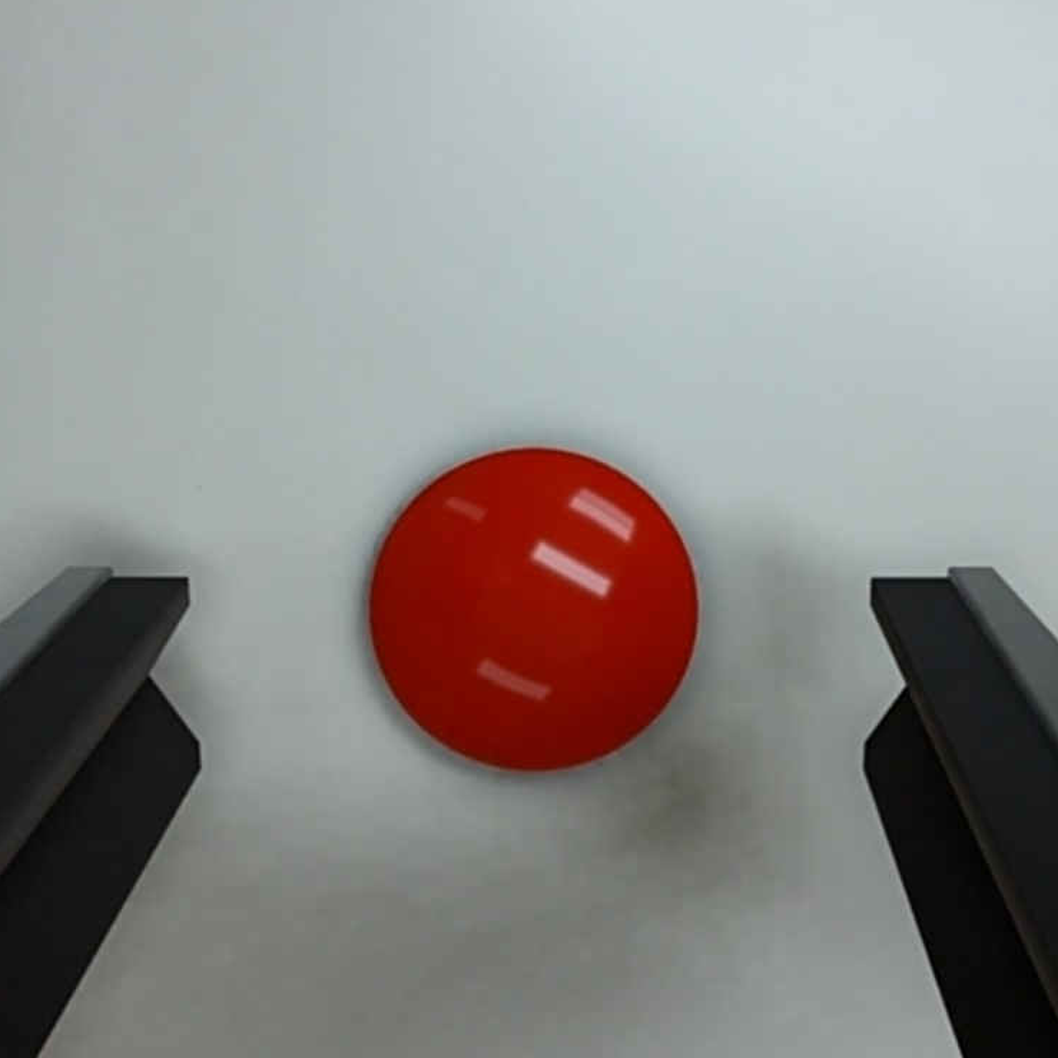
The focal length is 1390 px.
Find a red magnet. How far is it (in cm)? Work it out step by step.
Position in the image: (559, 602)
Opposite edges: (369, 609), (698, 609)
Size in pixels = 698 − 369 = 329 px
True size ≈ 3.9 cm
Distance = focal length × true size / size in pixels = 1390 × 3.9 / 329 = 16.5 cm
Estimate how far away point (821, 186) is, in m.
0.17
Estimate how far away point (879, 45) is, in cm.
16.3
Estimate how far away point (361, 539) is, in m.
0.17
